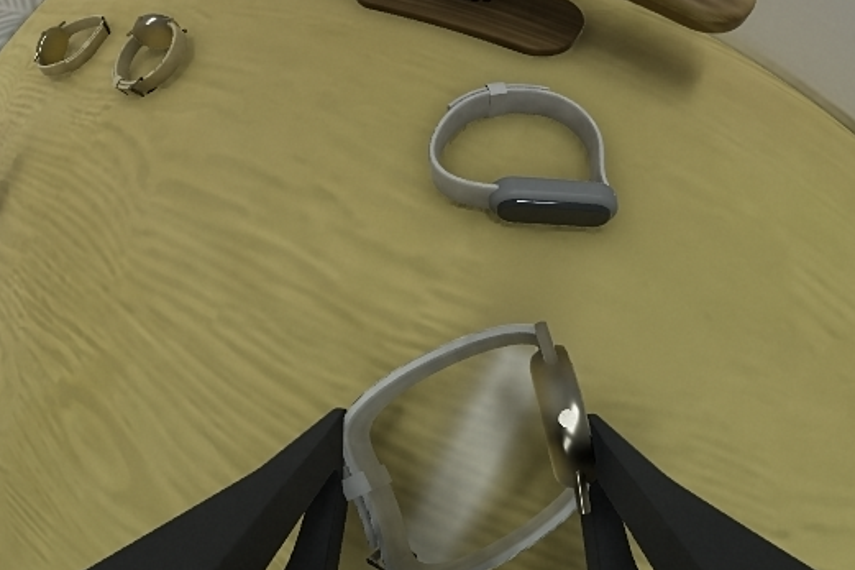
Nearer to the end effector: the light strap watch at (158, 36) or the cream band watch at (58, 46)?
light strap watch
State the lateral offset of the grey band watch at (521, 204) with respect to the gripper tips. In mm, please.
right 19
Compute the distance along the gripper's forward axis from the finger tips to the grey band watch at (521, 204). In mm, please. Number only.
79
